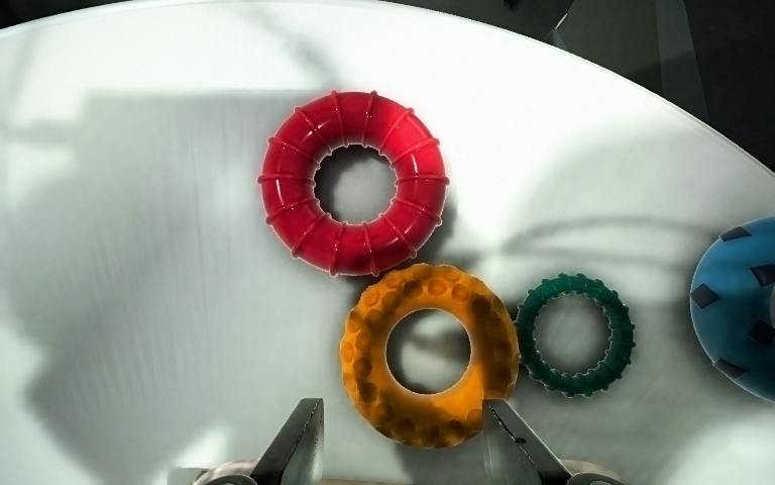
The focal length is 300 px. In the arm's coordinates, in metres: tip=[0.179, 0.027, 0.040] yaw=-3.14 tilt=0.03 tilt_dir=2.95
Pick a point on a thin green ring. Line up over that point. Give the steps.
Thin green ring: pixel (533, 357)
Where the gripper would land: (392, 359)
Gap right in the image: about 0.071 m
Gap up in the image: about 0.004 m
Image right, in the arm's axes = (cos(yaw), sin(yaw)) = (cos(-3.14), sin(-3.14)) = (-1.000, -0.002)
Image up, in the arm's axes = (-sin(yaw), cos(yaw)) = (0.002, -1.000)
Move = gap right * image right + gap up * image up = 0.071 * (-1.000, -0.002) + 0.004 * (0.002, -1.000) = (-0.071, -0.004) m
New position = tip + move = (0.179, 0.027) + (-0.071, -0.004) = (0.108, 0.023) m
Length of the move = sqrt((-0.071)^2 + (-0.004)^2) = 0.071 m
Lined up before moving (within 0.02 m)? 0.071 >= 0.02, so no
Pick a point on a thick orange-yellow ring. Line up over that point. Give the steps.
Thick orange-yellow ring: pixel (380, 409)
Where the gripper would land: (392, 359)
Gap right in the image: about -0.006 m
Gap up in the image: about -0.017 m
Image right, in the arm's axes = (cos(yaw), sin(yaw)) = (cos(-3.14), sin(-3.14)) = (-1.000, -0.002)
Image up, in the arm's axes = (-sin(yaw), cos(yaw)) = (0.002, -1.000)
Move = gap right * image right + gap up * image up = -0.006 * (-1.000, -0.002) + (-0.017) * (0.002, -1.000) = (0.006, 0.017) m
New position = tip + move = (0.179, 0.027) + (0.006, 0.017) = (0.185, 0.044) m
Length of the move = sqrt(0.006^2 + 0.017^2) = 0.018 m
Lined up before moving (within 0.02 m)? 0.018 < 0.02, so yes
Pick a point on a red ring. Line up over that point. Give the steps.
Red ring: pixel (418, 143)
Where the gripper would land: (392, 359)
Gap right in the image: about 0.011 m
Gap up in the image: about 0.108 m
Image right, in the arm's axes = (cos(yaw), sin(yaw)) = (cos(-3.14), sin(-3.14)) = (-1.000, -0.002)
Image up, in the arm's axes = (-sin(yaw), cos(yaw)) = (0.002, -1.000)
Move = gap right * image right + gap up * image up = 0.011 * (-1.000, -0.002) + 0.108 * (0.002, -1.000) = (-0.011, -0.108) m
New position = tip + move = (0.179, 0.027) + (-0.011, -0.108) = (0.168, -0.081) m
Length of the move = sqrt((-0.011)^2 + (-0.108)^2) = 0.109 m
Lined up before moving (within 0.02 m)? 0.109 >= 0.02, so no
